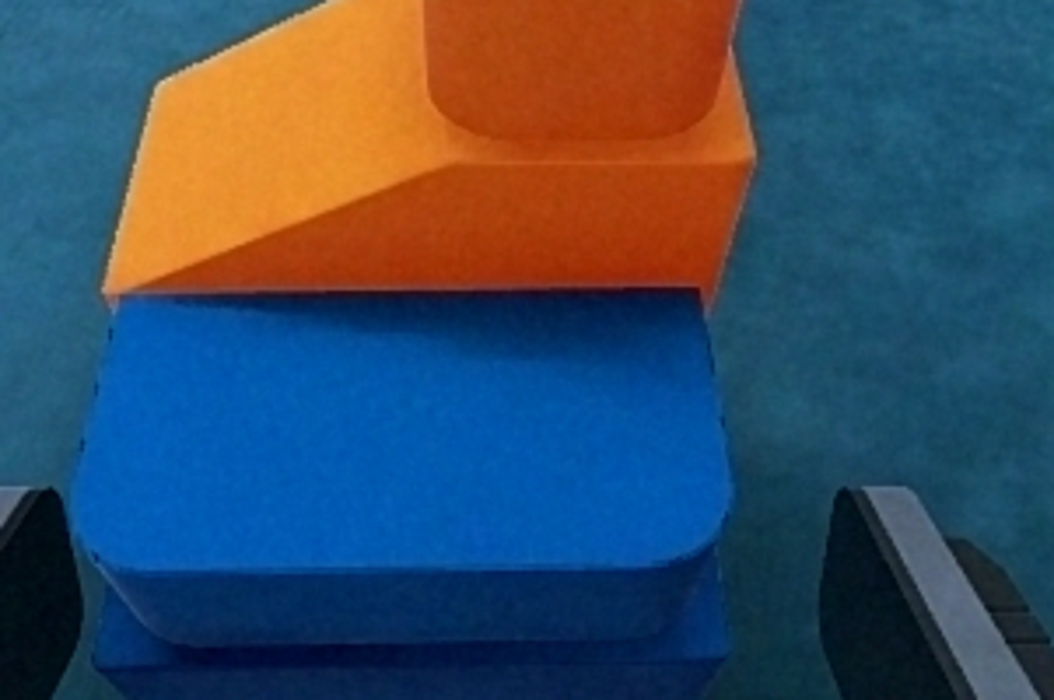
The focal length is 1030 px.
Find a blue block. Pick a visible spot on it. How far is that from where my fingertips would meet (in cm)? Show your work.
Where the fingertips would meet: pixel (450, 520), depth ~ 12.1 cm
Blue block: pixel (449, 467), depth ~ 9.3 cm
Forward = object depth - fingertip depth = 9.3 - 12.1 = -2.8 cm
Right of the fingertips ~ 0.1 cm
Down from the fingertips ~ -1.2 cm
Distance = sqrt(forward**2 + right**2 + down**2) = sqrt((-2.8)**2 + 0.1**2 + (-1.2)**2) = 3.0 cm
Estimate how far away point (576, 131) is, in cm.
9.1
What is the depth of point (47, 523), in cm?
10.9
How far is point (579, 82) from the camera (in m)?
0.086
